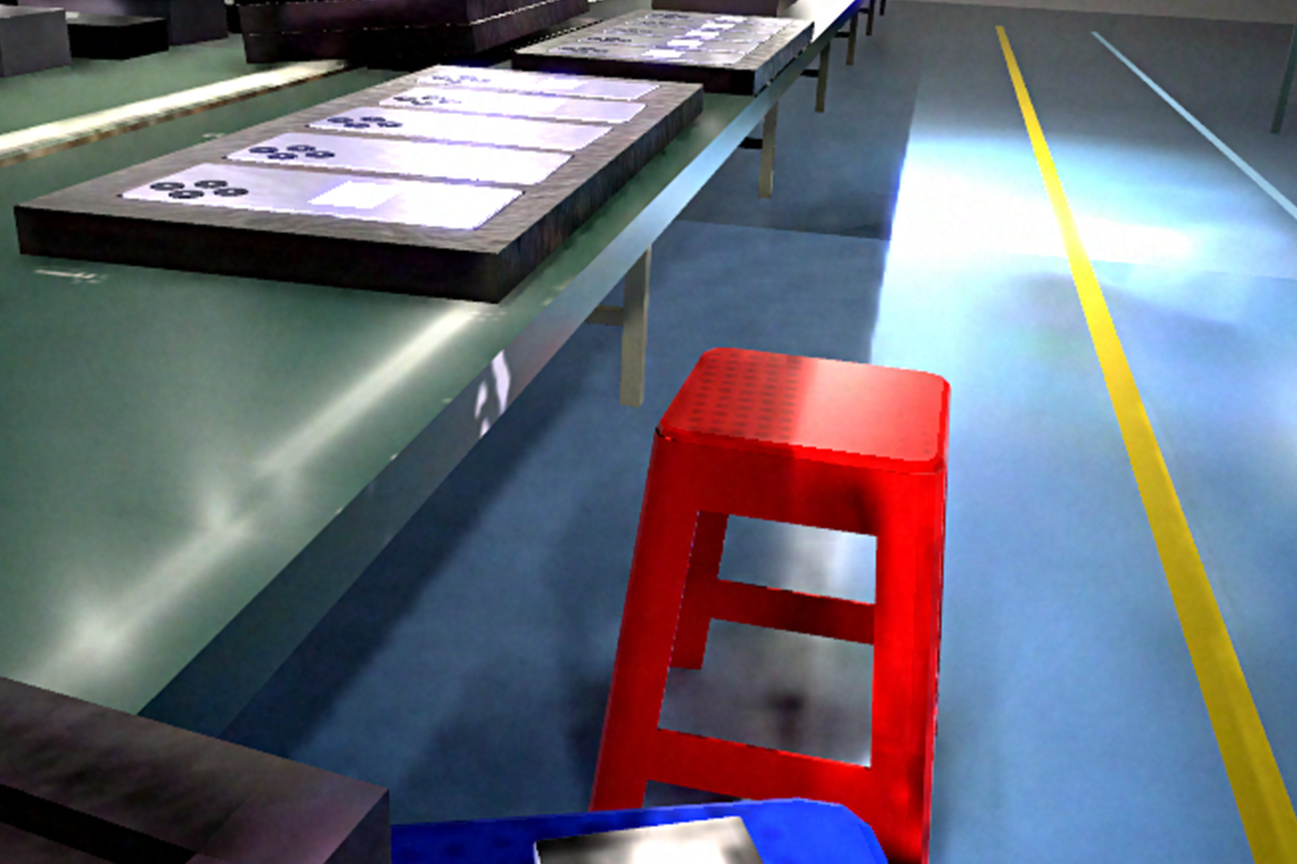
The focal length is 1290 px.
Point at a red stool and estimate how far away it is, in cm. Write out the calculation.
Position in the image: (751, 443)
Edges: (628, 586), (941, 641)
Span in the image = √((941 - 628)² + (641 - 586)²) = 318 px
Physical span ≈ 30.7 cm
Depth = focal length × physical span / span in the image = 1290 × 30.7 / 318 = 124.5 cm
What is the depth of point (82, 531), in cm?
31.6
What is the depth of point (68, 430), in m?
0.372
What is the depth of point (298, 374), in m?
0.421
